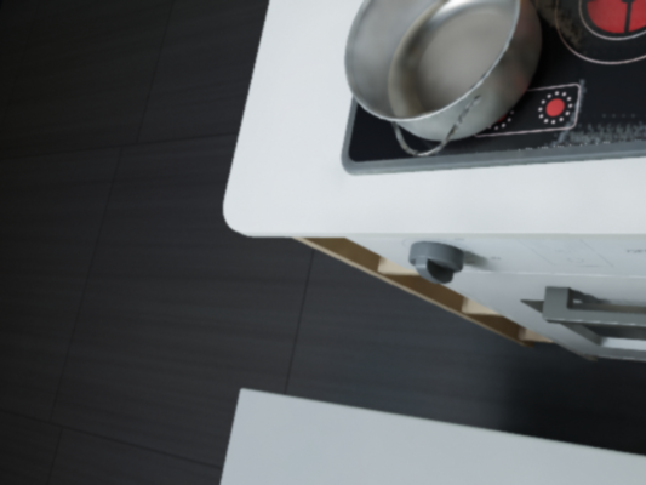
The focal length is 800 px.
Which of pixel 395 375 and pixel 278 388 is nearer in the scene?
pixel 395 375

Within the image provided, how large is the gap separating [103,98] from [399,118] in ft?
4.930

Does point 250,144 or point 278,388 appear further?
point 278,388

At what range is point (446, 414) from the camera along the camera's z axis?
107.9cm

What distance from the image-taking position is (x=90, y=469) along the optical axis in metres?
1.493

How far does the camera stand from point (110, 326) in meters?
1.582

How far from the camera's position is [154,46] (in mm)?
1783

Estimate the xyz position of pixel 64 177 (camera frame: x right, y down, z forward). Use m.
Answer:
(-0.596, -0.150, 1.850)

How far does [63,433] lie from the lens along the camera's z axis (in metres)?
1.573

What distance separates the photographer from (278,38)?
2.146 ft

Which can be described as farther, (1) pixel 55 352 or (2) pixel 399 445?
(1) pixel 55 352

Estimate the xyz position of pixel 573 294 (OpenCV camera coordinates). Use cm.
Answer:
(19.7, 4.0, 62.4)

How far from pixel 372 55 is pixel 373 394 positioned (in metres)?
0.715

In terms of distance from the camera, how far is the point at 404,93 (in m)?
0.546

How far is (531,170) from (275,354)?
0.877 m

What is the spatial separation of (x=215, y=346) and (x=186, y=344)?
0.244 feet

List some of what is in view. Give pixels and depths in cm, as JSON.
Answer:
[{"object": "silver metal pot", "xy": [445, 45], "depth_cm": 53.8}]

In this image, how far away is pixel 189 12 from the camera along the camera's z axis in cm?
173.8
